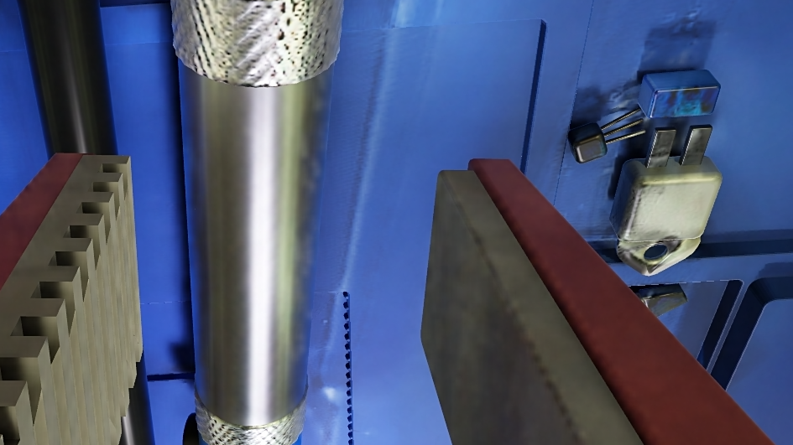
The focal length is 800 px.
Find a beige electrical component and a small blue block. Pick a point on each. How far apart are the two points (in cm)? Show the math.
Beige electrical component: at (675, 220), depth ~ 12.0 cm
Small blue block: at (699, 99), depth ~ 10.8 cm
Difference in the image plane ~ 1.7 cm
Depth difference = 12.0 - 10.8 = 1.2 cm
Total distance = sqrt(difference in the image plane**2 + depth difference**2) = sqrt(1.7**2 + 1.2**2) = 2.1 cm
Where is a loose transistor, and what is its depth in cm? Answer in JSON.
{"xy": [586, 147], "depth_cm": 11.3}
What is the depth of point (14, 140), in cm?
11.5
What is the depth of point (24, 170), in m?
0.119
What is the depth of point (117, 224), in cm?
6.5
